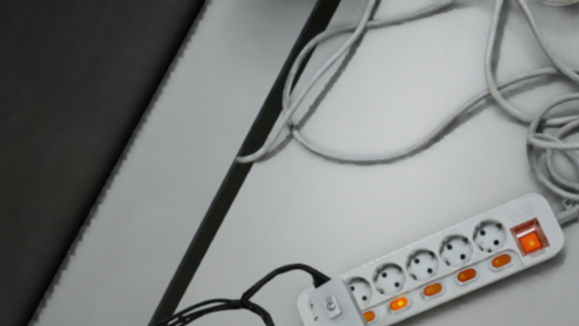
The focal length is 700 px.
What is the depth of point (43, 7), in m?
0.714
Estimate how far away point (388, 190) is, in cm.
87.5
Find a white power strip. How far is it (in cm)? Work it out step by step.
Position in the image: (396, 291)
Edges: (450, 227), (476, 288)
Apparent size = sqrt((476 - 450)**2 + (288 - 227)**2) = 66 px
Actual size ~ 7.6 cm
Depth = focal length * actual size / apparent size = 700 * 7.6 / 66 = 80.6 cm
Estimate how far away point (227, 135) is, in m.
0.930
